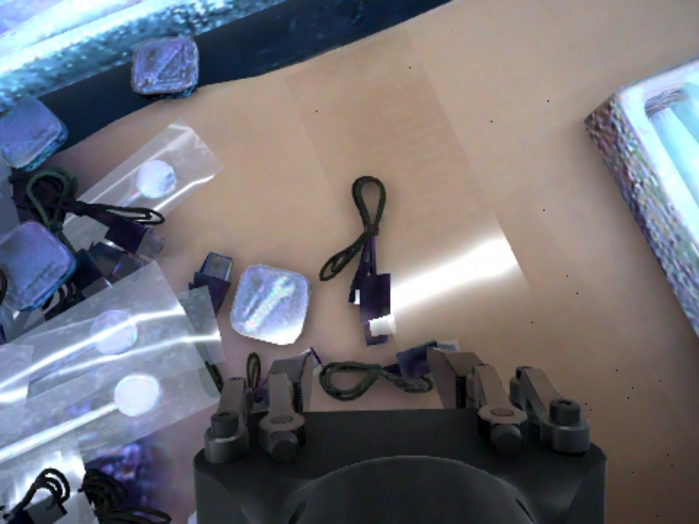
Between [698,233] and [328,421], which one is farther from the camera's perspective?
[698,233]

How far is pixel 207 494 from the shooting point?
0.107m

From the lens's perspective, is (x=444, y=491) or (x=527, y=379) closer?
(x=444, y=491)

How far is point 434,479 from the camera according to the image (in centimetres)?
8.0

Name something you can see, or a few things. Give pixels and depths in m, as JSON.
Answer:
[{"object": "bagged stick", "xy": [35, 422], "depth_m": 0.226}, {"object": "black cord", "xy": [379, 294], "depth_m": 0.270}]

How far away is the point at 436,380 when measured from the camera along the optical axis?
0.682 ft

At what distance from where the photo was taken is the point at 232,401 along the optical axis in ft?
0.431

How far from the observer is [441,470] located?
0.272ft

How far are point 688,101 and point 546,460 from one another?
0.830 ft

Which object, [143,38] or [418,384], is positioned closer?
[418,384]

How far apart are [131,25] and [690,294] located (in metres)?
0.343

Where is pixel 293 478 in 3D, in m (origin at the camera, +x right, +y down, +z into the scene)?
(-0.012, 0.045, 0.103)

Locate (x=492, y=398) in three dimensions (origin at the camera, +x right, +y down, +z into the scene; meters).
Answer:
(0.036, 0.034, 0.127)

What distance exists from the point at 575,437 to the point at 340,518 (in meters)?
0.061

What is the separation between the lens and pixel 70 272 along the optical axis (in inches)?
9.93

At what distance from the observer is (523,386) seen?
147 millimetres

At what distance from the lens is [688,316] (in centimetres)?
27.7

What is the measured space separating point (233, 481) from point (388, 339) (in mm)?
169
